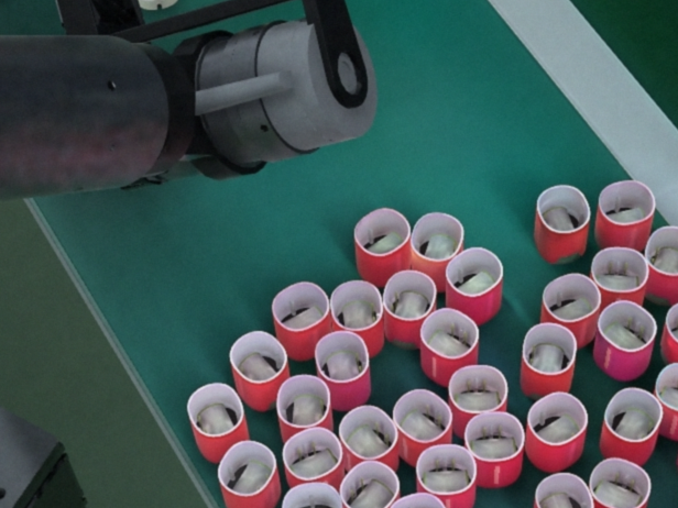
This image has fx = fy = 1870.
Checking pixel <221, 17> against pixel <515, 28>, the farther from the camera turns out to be pixel <515, 28>.
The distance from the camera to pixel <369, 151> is 107.7 cm.
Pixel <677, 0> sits 112.9 cm from the camera.
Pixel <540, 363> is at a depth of 98.3 cm.
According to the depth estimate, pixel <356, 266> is 104.0 cm from the camera.
